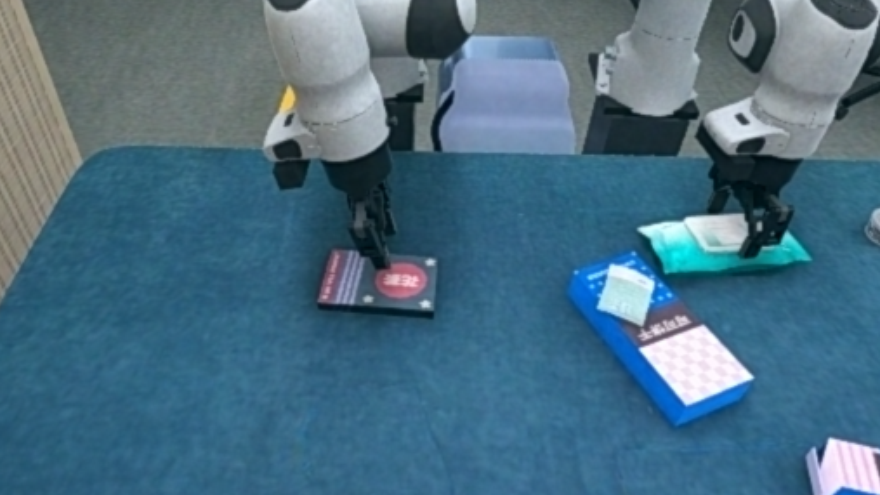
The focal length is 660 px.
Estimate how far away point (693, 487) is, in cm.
69.0
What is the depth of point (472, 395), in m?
0.762
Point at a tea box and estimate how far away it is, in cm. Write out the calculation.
Pixel: (370, 294)
Edge pixels: (324, 279), (435, 288)
Size in pixels = sqrt((435 - 324)**2 + (288 - 279)**2) = 111 px
Real size ~ 14.4 cm
Distance from the camera = focal length * real size / size in pixels = 660 * 14.4 / 111 = 85.6 cm
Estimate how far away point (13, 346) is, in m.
0.787
